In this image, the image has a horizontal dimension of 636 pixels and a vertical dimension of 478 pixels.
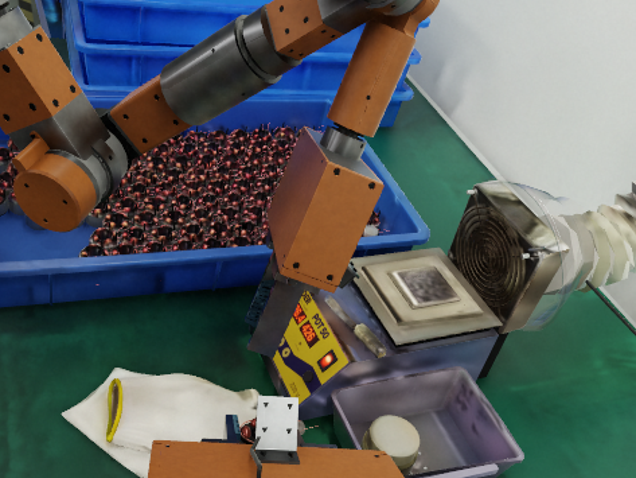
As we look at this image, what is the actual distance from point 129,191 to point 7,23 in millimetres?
418

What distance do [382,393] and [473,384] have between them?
0.10m

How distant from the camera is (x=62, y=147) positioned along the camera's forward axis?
0.60 meters

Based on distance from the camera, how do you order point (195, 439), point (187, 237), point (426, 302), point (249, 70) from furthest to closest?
1. point (187, 237)
2. point (426, 302)
3. point (195, 439)
4. point (249, 70)

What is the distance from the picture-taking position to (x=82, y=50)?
41.34 inches

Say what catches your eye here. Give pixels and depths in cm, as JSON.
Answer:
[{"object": "empty blue tray", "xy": [133, 8], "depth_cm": 107.6}]

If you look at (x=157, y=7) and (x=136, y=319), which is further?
(x=157, y=7)

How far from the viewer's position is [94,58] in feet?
3.53

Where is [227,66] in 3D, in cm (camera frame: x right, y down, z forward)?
(-6.9, -13.2, 55.9)

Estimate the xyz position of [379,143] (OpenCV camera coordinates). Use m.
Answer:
(0.108, -0.166, 1.274)

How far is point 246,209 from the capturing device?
98.6 centimetres

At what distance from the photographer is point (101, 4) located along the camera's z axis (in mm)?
1059

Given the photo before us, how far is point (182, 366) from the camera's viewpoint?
0.78 m

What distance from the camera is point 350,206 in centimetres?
50.5

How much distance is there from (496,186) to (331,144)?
30.7 cm

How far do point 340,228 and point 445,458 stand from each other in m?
0.36

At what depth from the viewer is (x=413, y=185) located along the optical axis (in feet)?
3.88

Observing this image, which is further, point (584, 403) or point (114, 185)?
point (584, 403)
